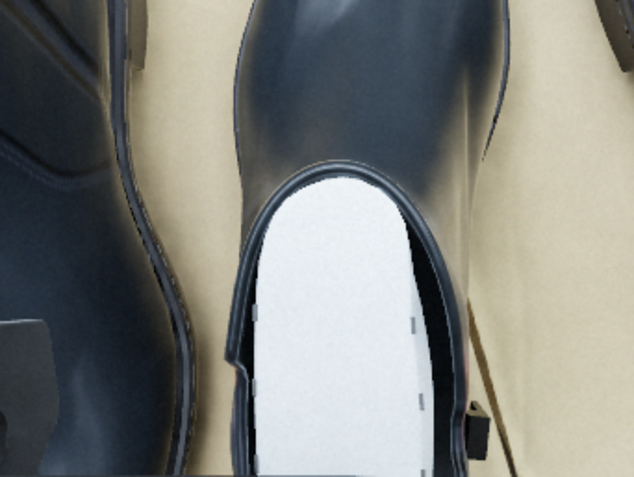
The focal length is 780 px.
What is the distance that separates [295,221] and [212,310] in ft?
0.551

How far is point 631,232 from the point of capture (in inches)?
11.12

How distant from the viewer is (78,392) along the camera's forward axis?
0.241m

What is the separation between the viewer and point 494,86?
0.249m

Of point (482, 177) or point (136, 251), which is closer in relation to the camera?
point (136, 251)

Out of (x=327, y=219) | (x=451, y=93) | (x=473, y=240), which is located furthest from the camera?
(x=473, y=240)

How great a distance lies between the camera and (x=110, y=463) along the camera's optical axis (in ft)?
0.811

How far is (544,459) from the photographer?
0.917 ft

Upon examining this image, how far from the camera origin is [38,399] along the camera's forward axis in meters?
0.103

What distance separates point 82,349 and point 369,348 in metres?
0.133

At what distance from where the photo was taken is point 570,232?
0.284m

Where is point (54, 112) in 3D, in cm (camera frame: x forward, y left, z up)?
(22.2, 7.2, 3.5)

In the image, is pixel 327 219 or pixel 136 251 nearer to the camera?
pixel 327 219

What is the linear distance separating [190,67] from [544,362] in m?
0.172

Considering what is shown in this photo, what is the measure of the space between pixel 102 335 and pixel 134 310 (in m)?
0.013

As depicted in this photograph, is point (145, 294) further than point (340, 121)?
Yes

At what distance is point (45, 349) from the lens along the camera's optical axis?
0.106m

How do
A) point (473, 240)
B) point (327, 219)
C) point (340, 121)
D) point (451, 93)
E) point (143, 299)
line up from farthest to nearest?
1. point (473, 240)
2. point (143, 299)
3. point (451, 93)
4. point (340, 121)
5. point (327, 219)

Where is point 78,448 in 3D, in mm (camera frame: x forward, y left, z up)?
(244, 73, -64)

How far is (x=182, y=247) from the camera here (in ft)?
0.971

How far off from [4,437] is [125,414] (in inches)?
6.23

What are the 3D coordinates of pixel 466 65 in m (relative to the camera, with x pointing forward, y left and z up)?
(0.239, -0.046, 0.053)
